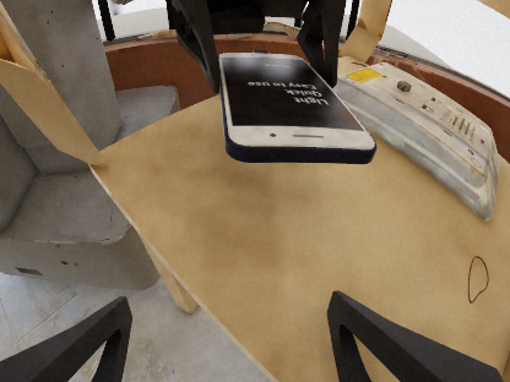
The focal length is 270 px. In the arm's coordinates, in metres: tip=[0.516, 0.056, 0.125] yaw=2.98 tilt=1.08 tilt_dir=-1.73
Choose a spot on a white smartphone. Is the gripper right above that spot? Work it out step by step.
White smartphone: pixel (289, 109)
Going straight down, the gripper lands at: (229, 328)
Gap right in the image: about 0.033 m
Gap up in the image: about 0.088 m
Image right, in the arm's axes = (cos(yaw), sin(yaw)) = (cos(2.98), sin(2.98)) = (-0.987, 0.161)
Image up, in the arm's axes = (-sin(yaw), cos(yaw)) = (-0.161, -0.987)
Move = gap right * image right + gap up * image up = 0.033 * (-0.987, 0.161) + 0.088 * (-0.161, -0.987) = (-0.047, -0.082) m
New position = tip + move = (0.516, 0.056) + (-0.047, -0.082) = (0.469, -0.026) m
Length of the move = sqrt((-0.047)^2 + (-0.082)^2) = 0.095 m
Lined up (within 0.02 m)? 0.095 >= 0.02, so no
